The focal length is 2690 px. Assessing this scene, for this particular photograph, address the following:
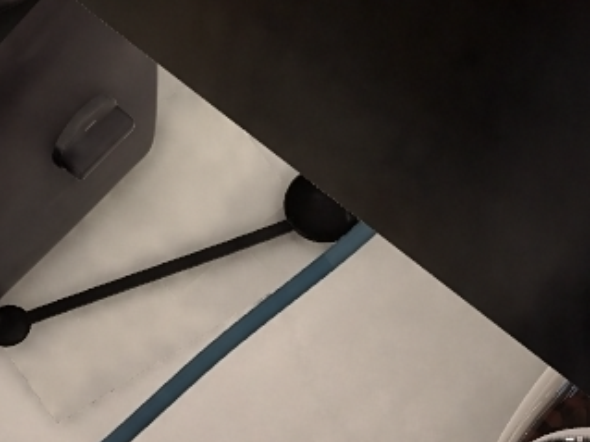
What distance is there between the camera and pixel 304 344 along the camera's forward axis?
1.323 metres

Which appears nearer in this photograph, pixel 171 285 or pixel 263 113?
pixel 263 113

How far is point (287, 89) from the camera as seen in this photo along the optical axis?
25.65 inches

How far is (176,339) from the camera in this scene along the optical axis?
1319 millimetres

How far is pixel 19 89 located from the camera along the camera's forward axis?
1167 mm

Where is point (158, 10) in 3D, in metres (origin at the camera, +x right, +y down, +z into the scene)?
(-0.034, -0.053, 0.670)

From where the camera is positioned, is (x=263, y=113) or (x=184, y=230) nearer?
(x=263, y=113)

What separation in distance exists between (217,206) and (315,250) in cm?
5.5

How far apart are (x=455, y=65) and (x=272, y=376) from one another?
74.1 centimetres

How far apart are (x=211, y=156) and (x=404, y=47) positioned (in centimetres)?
77.4

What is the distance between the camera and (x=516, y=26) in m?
0.553

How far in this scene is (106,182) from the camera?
1329 millimetres

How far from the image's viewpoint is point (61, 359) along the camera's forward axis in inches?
51.64

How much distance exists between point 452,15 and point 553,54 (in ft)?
0.092

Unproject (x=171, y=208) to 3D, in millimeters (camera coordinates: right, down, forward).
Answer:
(-62, -6, 1351)

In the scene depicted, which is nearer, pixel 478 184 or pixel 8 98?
pixel 478 184

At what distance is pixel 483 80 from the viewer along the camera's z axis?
0.580 meters
